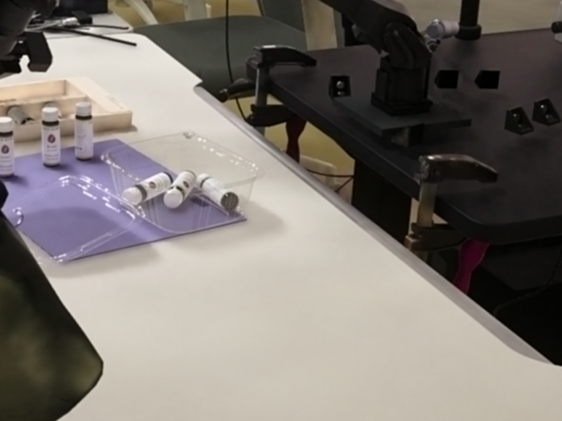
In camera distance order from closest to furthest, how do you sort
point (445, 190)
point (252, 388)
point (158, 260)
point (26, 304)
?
point (26, 304) → point (252, 388) → point (158, 260) → point (445, 190)

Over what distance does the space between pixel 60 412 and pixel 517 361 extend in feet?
2.072

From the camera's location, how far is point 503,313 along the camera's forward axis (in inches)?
83.57

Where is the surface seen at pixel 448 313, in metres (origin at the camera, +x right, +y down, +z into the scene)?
(0.178, 0.110, 1.447)

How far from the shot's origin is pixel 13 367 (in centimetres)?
82.6

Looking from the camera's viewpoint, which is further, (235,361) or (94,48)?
(94,48)

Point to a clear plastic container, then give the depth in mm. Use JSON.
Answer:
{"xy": [58, 231], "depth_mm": 1542}

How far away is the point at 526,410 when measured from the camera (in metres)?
1.271

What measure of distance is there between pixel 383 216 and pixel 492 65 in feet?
1.347

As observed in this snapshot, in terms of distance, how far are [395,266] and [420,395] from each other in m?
0.288

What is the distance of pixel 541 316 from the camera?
2.132 meters

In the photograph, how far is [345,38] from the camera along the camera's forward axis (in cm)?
329.7

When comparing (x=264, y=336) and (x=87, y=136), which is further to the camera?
(x=87, y=136)

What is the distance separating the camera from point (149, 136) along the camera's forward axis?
190.9 cm

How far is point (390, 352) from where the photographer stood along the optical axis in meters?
1.360

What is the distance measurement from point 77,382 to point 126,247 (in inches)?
27.75

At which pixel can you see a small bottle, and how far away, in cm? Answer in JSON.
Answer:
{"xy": [53, 147], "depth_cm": 175.7}

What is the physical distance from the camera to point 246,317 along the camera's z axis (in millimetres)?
1411

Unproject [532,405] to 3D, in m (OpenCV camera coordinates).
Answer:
(0.236, 0.183, 1.281)
